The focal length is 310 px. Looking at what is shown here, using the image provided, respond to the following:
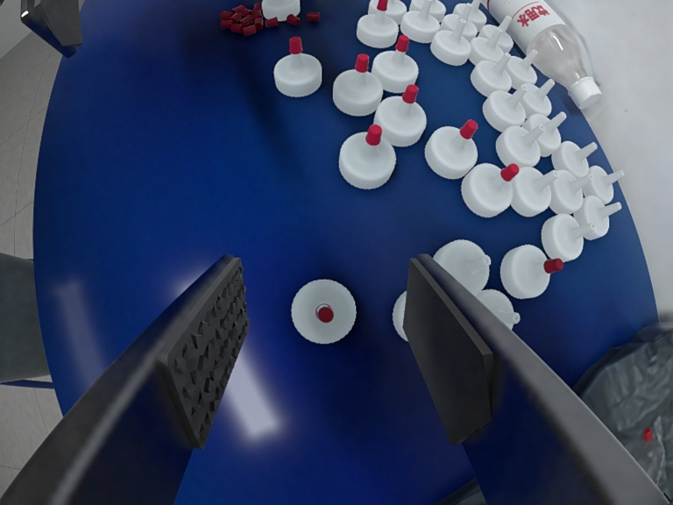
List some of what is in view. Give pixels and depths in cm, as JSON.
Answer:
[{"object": "red-tipped white cap", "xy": [481, 179], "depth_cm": 16.9}, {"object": "finished cap", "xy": [356, 88], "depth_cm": 17.6}, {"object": "nozzle cap", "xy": [307, 325], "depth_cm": 14.9}]

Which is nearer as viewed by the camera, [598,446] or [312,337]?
[598,446]

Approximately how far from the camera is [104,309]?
6.22 inches

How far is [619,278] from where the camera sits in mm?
178

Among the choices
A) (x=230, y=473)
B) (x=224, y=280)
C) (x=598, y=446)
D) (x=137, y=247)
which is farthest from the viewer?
(x=137, y=247)

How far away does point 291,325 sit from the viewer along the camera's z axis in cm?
16.3

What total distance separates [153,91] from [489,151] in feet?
0.857

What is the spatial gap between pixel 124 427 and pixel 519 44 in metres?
0.349

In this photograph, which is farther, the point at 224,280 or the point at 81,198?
the point at 81,198

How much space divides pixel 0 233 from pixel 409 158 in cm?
184.1

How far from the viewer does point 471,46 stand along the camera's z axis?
0.197 m

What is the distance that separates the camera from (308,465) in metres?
0.147

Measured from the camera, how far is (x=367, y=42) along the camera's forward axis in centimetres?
20.2

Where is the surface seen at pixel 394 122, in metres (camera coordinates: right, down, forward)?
(0.036, -0.080, 0.174)

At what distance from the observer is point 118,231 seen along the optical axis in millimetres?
168

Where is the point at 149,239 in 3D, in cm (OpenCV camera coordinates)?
(-11.8, -0.8, 16.8)

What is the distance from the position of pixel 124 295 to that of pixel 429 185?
0.676 ft

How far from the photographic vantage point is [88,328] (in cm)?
15.4
